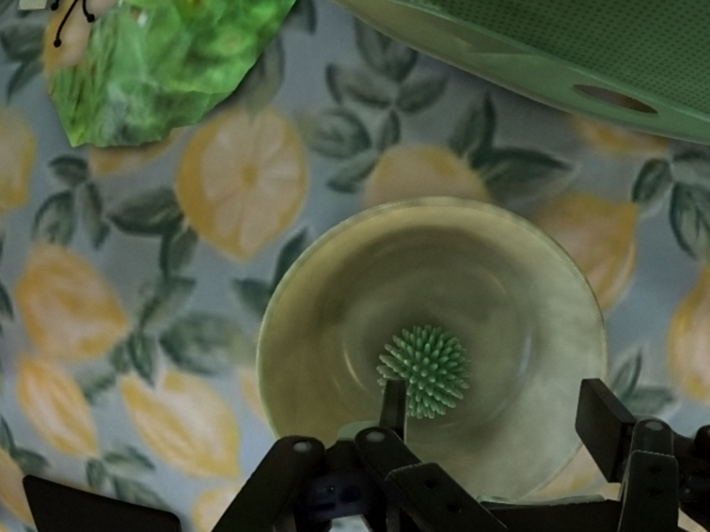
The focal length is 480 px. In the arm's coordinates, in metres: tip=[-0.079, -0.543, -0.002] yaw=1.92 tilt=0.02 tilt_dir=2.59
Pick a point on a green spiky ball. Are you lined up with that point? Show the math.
Green spiky ball: pixel (422, 362)
Going straight down, the gripper lands at: (467, 336)
Error right in the image ≈ -0.024 m
Error up in the image ≈ -0.001 m
Image right, in the arm's axes = (cos(yaw), sin(yaw)) = (cos(1.92), sin(1.92)) = (-0.342, 0.940)
Image up, in the arm's axes = (-sin(yaw), cos(yaw)) = (-0.940, -0.342)
Move = error right × image right + error up × image up = -0.024 × (-0.342, 0.940) + (-0.001) × (-0.940, -0.342) = (0.009, -0.022) m
Goal = tip + move = (-0.079, -0.543) + (0.009, -0.022) = (-0.070, -0.565) m
Distance to move = √(0.009² + (-0.022)²) = 0.024 m
Lined up (within 0.02 m)? 0.024 ≥ 0.02, so no
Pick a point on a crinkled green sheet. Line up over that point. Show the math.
Crinkled green sheet: pixel (172, 34)
Going straight down, the gripper lands at: (467, 336)
Error right in the image ≈ -0.153 m
Error up in the image ≈ 0.160 m
Image right, in the arm's axes = (cos(yaw), sin(yaw)) = (cos(1.92), sin(1.92)) = (-0.342, 0.940)
Image up, in the arm's axes = (-sin(yaw), cos(yaw)) = (-0.940, -0.342)
Move = error right × image right + error up × image up = -0.153 × (-0.342, 0.940) + 0.160 × (-0.940, -0.342) = (-0.098, -0.199) m
Goal = tip + move = (-0.079, -0.543) + (-0.098, -0.199) = (-0.177, -0.742) m
Distance to move = √((-0.098)² + (-0.199)²) = 0.222 m
Already lined up (within 0.02 m)? 0.222 ≥ 0.02, so no
